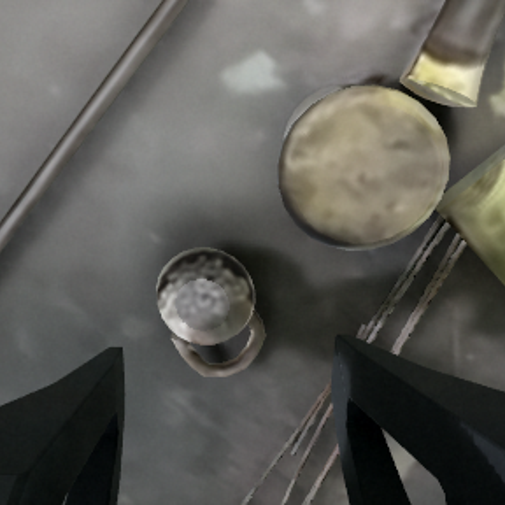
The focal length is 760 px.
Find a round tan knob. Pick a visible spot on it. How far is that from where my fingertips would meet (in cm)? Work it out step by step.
Where the fingertips would meet: pixel (227, 368), depth ≈ 15.4 cm
Round tan knob: pixel (386, 158), depth ≈ 14.2 cm
Ahead = object depth - fingertip depth = 14.2 - 15.4 = -1.2 cm
Right of the fingertips ≈ 2.9 cm
Down from the fingertips ≈ -4.1 cm
Distance = sqrt(ahead^2 + right^2 + down^2) = sqrt((-1.2)^2 + 2.9^2 + (-4.1)^2) = 5.2 cm
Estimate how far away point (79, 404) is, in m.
0.11
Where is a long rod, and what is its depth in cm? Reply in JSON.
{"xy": [23, 204], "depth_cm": 16.5}
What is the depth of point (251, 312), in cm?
17.2
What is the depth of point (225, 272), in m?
0.17
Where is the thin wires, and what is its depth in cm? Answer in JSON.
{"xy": [426, 293], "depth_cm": 17.8}
